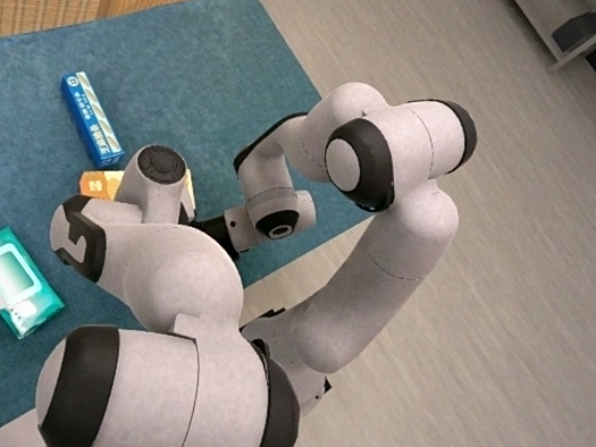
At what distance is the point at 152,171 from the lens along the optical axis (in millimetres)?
813

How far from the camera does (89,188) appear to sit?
118.9 cm

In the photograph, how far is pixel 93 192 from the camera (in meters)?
1.191

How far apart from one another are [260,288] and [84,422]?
1776 mm

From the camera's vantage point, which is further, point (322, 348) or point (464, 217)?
point (464, 217)

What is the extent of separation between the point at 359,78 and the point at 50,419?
8.625 ft

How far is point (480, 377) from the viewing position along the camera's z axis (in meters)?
2.541

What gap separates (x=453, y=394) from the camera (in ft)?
8.006

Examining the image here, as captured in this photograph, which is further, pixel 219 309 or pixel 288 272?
pixel 288 272

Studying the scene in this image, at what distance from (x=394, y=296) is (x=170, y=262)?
1.438ft

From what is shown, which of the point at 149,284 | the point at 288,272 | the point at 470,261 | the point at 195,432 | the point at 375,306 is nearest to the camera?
the point at 195,432

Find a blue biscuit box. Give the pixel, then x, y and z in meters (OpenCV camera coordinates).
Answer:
[99, 136], at (-0.417, -0.183, 1.246)

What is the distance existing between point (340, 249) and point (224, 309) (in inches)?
76.03

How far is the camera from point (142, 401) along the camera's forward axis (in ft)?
1.451

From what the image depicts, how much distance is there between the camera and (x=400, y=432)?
2256mm

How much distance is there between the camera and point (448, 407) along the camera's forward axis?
7.889ft

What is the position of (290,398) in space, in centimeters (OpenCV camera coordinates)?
(-0.7, 14.7, 50.7)

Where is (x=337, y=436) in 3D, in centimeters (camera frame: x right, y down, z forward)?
(13.8, 74.4, 212.9)
